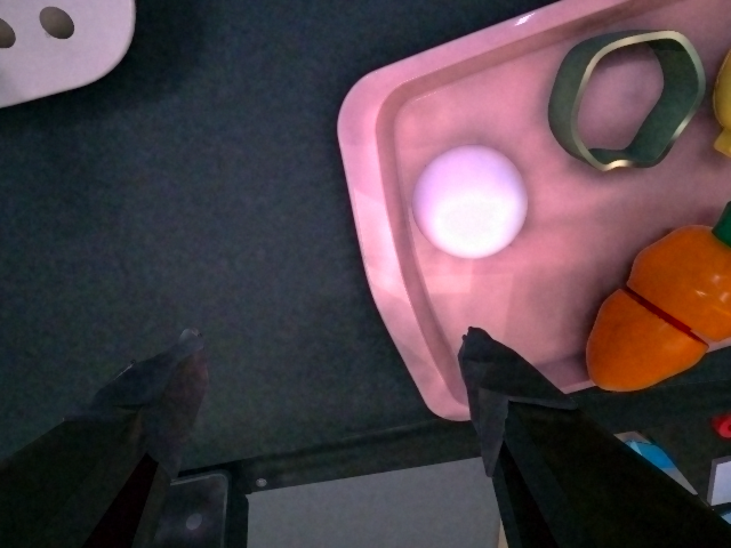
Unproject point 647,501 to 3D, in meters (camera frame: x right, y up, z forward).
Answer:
(0.037, -0.030, 0.065)

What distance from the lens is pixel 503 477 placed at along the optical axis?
3.64 inches

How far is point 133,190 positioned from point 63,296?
0.172 feet

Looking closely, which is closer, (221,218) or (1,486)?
(1,486)

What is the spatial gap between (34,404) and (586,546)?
221mm

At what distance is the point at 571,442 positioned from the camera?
0.076m

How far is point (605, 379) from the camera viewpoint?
195 mm

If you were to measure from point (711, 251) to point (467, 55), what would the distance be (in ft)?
0.333

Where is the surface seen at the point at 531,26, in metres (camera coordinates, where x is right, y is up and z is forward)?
(0.050, 0.074, 0.147)

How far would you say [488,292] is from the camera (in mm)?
200

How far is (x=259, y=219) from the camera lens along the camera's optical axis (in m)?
0.179

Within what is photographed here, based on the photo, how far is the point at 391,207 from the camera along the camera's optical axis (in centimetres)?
17.2

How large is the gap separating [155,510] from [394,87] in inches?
5.01

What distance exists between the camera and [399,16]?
0.153 meters

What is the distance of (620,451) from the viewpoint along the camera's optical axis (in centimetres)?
7.4

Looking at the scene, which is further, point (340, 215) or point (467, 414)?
point (467, 414)

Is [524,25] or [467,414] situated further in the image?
[467,414]
